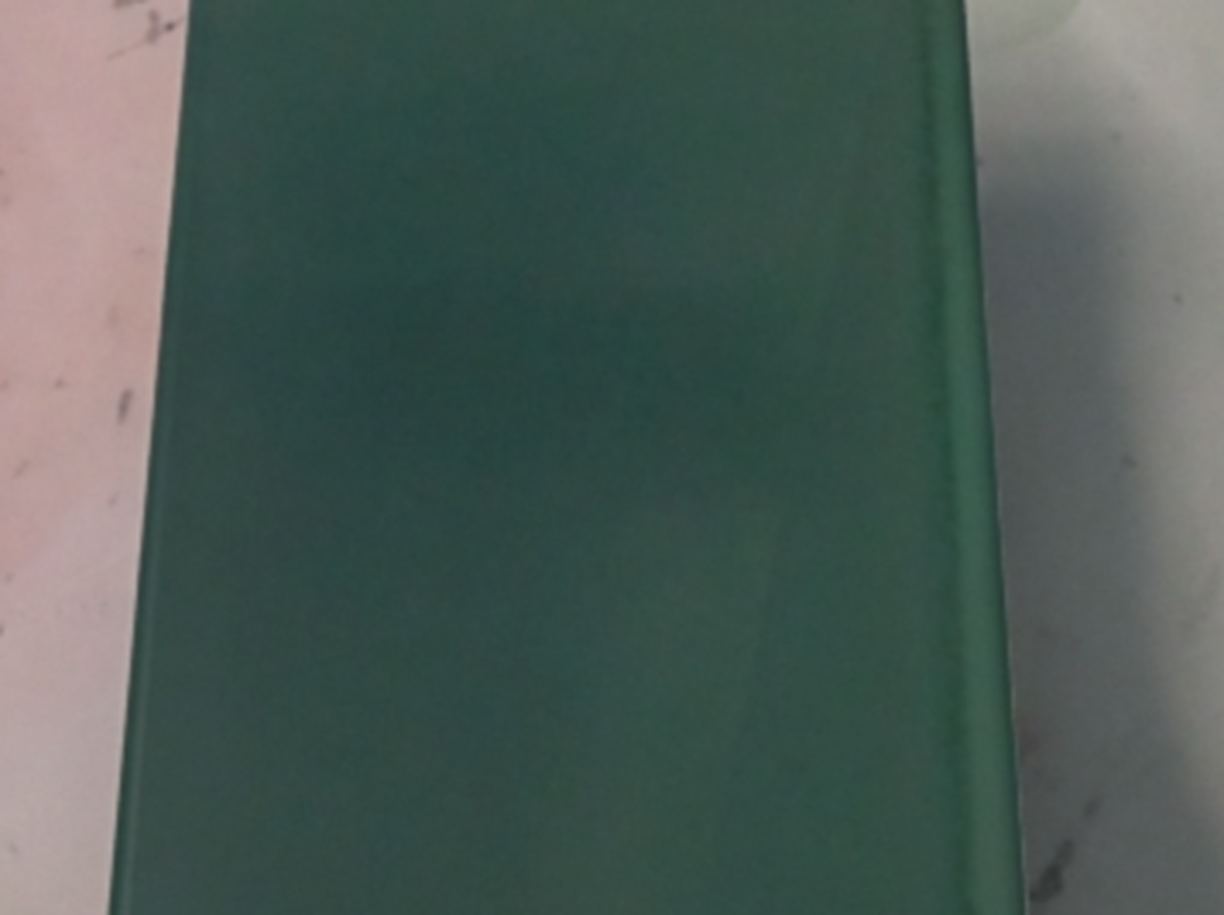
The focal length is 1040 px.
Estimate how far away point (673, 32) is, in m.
0.093
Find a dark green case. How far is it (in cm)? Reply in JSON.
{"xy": [690, 255], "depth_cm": 8.9}
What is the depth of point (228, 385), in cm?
8.7
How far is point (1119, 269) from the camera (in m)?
0.138
